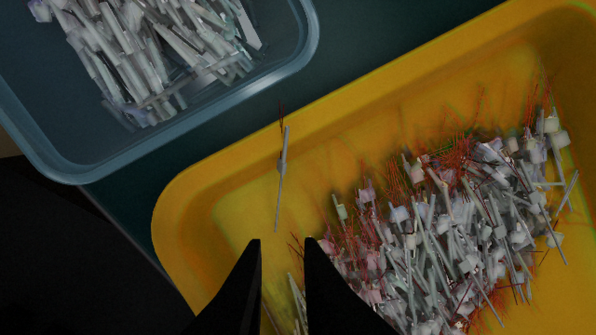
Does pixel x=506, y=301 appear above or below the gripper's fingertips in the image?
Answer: below
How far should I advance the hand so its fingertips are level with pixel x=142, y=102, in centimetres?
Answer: around 7.7 cm
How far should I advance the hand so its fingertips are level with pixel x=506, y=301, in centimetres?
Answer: around 4.2 cm
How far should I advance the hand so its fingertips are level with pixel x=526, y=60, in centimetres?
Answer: around 10.5 cm
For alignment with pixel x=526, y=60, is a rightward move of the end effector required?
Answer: yep
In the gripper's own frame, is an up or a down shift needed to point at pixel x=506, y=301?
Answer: down
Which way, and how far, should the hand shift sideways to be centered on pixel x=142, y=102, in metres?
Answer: 0.068 m left
